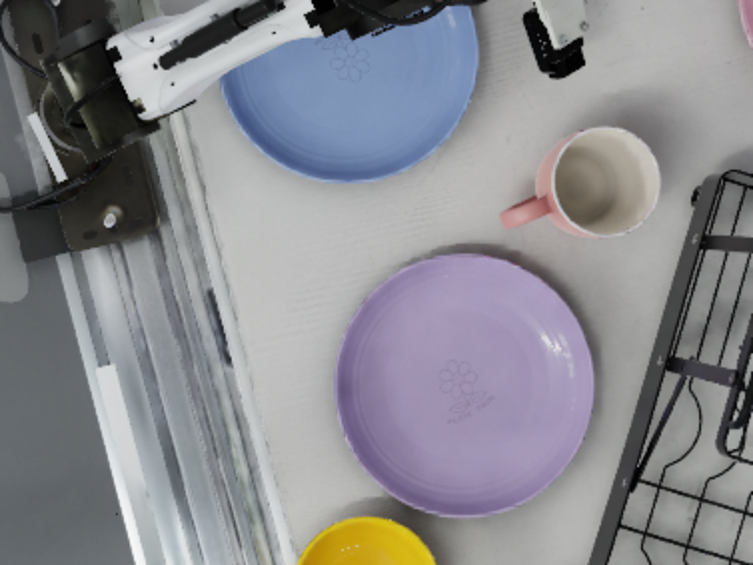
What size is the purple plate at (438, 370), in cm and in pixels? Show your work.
Physical span: about 19.9 cm
Opposite edges: (371, 478), (557, 292)
Span in the image = sqrt((557 - 371)^2 + (478 - 292)^2) = 263 px
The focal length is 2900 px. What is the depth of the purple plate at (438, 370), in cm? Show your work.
Depth = focal length * physical span / span in the image = 2900 * 19.9 / 263 = 219.4 cm
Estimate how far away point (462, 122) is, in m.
2.218
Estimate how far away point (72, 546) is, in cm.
217.2
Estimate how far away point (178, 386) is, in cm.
217.1
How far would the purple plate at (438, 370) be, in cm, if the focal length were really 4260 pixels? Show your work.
Depth = focal length * physical span / span in the image = 4260 * 19.9 / 263 = 322.3 cm
